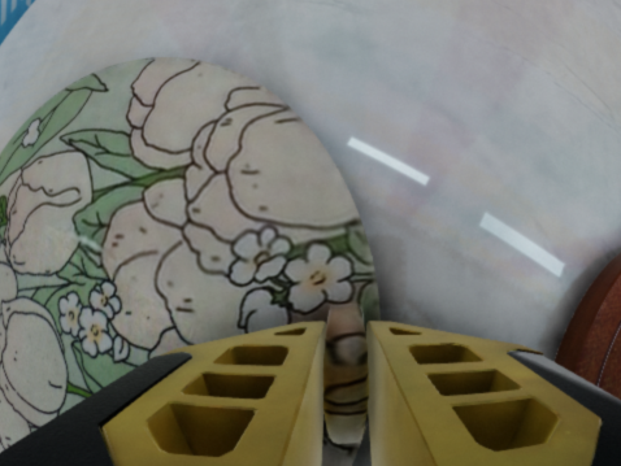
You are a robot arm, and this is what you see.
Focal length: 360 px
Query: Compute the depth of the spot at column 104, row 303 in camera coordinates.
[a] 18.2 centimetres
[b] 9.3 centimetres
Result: [b]
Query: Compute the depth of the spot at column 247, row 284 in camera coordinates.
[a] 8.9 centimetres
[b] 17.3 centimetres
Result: [a]
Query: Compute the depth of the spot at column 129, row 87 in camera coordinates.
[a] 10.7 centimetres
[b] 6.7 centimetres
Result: [a]
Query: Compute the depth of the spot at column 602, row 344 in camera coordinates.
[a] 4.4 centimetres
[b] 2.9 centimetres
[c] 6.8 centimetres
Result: [c]
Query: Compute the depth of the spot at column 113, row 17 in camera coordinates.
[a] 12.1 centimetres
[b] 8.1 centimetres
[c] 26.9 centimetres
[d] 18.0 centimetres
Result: [a]
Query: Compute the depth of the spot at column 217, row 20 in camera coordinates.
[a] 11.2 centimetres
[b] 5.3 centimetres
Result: [a]
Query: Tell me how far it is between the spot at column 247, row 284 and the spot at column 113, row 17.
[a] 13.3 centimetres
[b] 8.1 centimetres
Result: [a]
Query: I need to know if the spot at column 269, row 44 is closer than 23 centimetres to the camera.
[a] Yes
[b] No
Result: [a]
